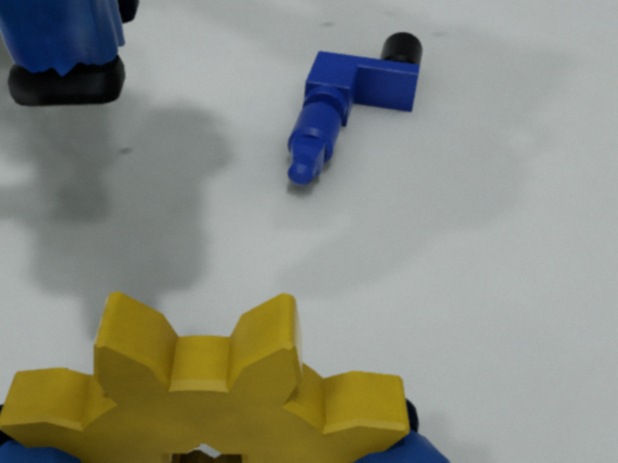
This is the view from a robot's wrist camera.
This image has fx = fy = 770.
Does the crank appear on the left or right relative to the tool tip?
Right.
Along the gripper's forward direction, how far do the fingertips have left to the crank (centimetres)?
17.1 cm.
